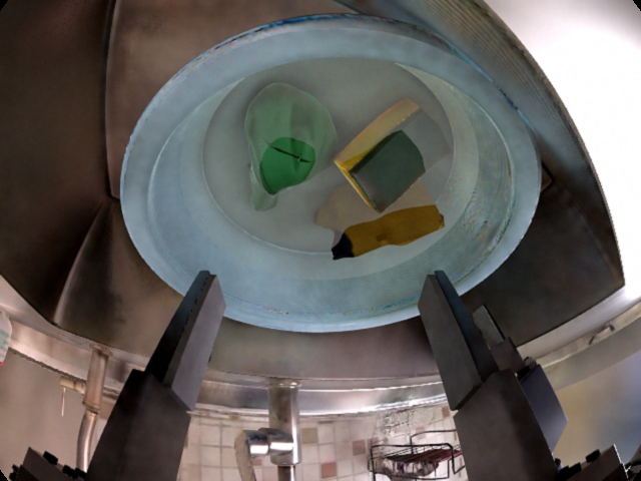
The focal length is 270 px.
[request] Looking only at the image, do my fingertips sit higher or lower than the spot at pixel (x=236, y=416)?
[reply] In the image, the fingertips appear higher than the spot at pixel (x=236, y=416).
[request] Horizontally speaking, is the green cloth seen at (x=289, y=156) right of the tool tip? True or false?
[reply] False
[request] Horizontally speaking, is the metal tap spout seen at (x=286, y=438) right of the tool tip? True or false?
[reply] False
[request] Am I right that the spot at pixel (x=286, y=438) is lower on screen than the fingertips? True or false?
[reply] True.
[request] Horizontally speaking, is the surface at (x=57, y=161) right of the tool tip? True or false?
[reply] False
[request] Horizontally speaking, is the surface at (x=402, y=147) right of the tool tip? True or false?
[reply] True
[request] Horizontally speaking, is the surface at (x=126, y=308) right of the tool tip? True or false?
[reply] False
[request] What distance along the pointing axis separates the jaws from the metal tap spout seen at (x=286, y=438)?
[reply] 2.4 cm along the approach axis.
